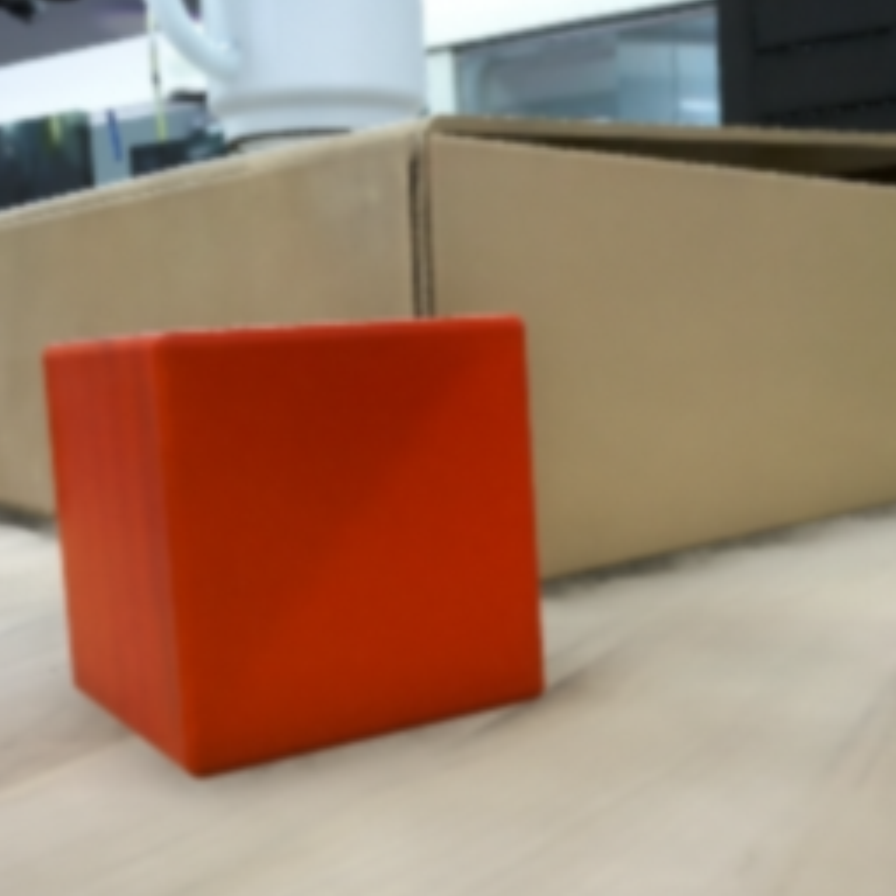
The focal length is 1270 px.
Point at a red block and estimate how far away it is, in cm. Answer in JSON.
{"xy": [197, 586], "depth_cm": 14.4}
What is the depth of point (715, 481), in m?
0.270
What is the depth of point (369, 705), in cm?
15.7
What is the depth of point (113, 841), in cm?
13.1
